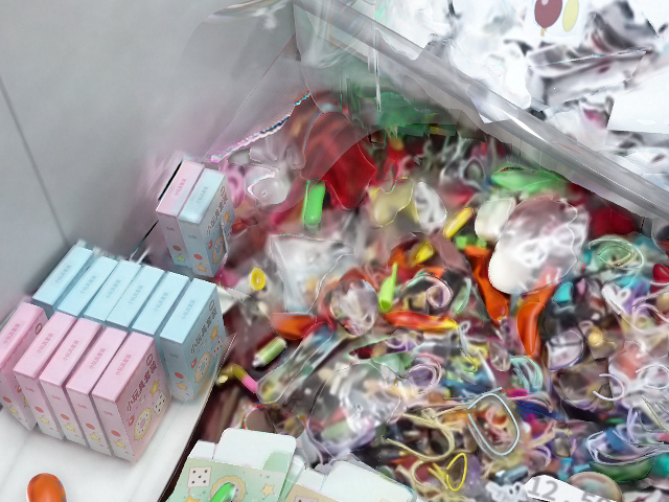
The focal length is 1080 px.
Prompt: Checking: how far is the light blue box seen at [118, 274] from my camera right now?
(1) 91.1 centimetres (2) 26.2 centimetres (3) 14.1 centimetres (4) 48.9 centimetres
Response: (1) 91.1 centimetres

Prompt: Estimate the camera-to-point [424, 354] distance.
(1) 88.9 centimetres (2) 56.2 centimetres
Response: (1) 88.9 centimetres

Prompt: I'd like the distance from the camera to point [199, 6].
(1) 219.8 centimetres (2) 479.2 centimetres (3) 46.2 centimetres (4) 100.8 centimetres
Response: (4) 100.8 centimetres

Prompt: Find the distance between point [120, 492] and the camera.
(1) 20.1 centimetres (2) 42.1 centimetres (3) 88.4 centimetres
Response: (3) 88.4 centimetres

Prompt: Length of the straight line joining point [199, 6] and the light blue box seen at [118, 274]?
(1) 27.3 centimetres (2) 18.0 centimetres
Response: (1) 27.3 centimetres

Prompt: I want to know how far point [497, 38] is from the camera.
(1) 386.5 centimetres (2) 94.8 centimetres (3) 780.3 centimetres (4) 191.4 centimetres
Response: (2) 94.8 centimetres

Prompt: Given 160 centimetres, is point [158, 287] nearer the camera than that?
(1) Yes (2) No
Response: (1) Yes

